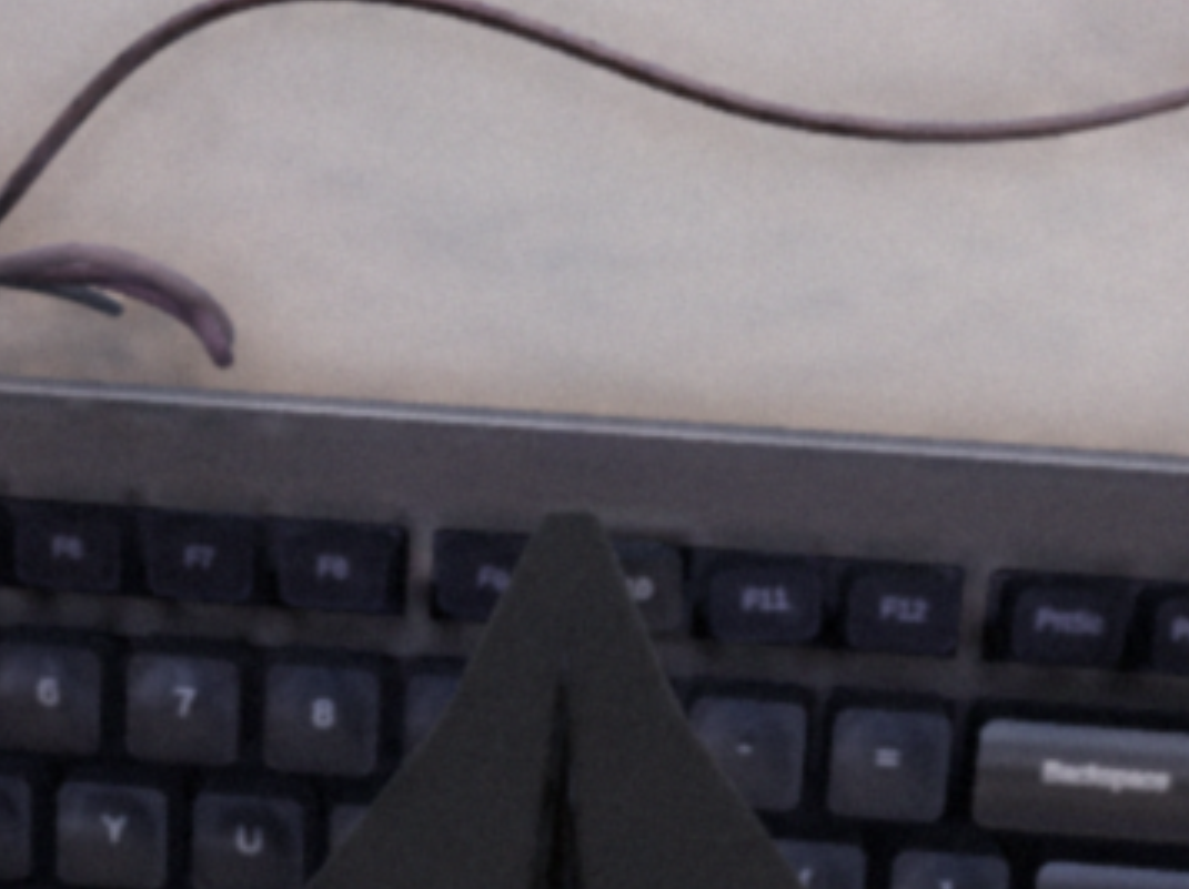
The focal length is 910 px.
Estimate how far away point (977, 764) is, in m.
0.120
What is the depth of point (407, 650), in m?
0.126
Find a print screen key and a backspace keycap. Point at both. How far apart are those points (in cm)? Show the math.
Print screen key: at (1087, 617), depth ≈ 11.8 cm
Backspace keycap: at (1074, 767), depth ≈ 12.0 cm
Gap across the image ≈ 2.0 cm
Depth gap = 12.0 − 11.8 = 0.2 cm
Total distance = √(gap across the image² + depth gap²) = √(2.0² + 0.2²) = 2.0 cm
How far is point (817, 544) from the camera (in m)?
0.123
